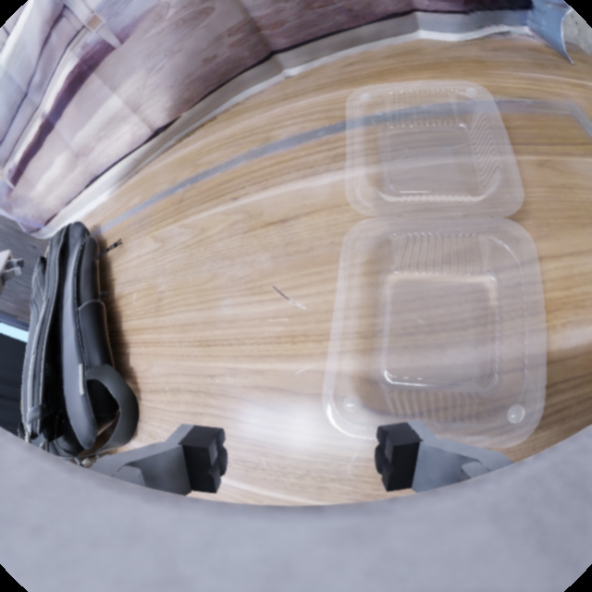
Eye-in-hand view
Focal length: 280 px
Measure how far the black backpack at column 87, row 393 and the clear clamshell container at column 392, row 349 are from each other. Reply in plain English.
Best guess: 317 mm.

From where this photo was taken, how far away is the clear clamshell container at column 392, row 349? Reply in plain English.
About 179 mm from the camera.

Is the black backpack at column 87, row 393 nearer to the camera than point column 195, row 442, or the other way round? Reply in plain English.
Point column 195, row 442, I think.

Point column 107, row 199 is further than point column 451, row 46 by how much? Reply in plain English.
My estimate is 240 mm.

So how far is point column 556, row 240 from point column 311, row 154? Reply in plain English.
It comes to 253 mm.

